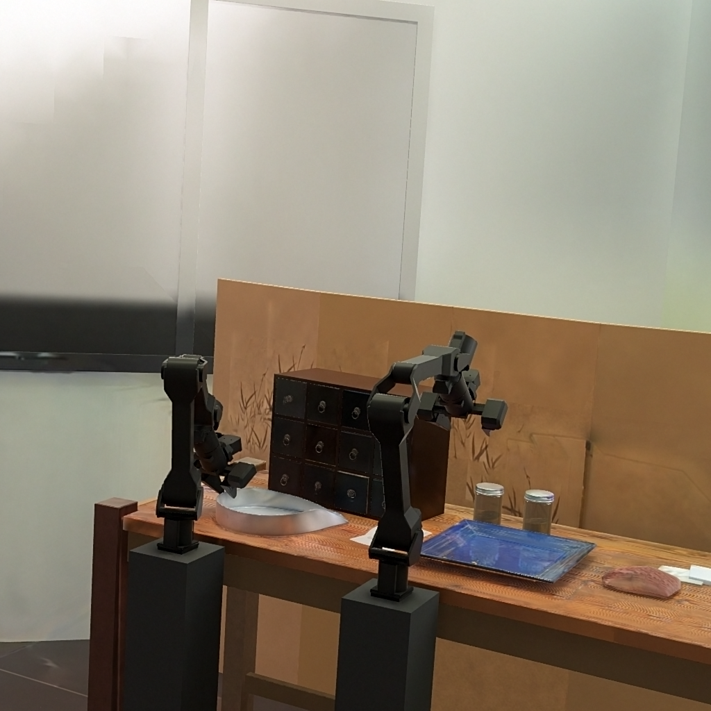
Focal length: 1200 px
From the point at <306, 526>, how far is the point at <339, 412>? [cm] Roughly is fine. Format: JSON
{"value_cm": 31}
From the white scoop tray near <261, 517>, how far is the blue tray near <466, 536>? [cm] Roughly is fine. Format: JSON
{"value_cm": 45}
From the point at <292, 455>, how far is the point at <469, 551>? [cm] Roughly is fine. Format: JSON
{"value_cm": 56}
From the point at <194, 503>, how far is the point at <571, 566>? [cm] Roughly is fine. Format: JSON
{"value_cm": 77}
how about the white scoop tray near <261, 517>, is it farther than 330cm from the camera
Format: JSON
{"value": false}
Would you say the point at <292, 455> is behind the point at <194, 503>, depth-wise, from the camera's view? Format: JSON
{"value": true}
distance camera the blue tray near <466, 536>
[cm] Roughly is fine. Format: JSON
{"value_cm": 261}
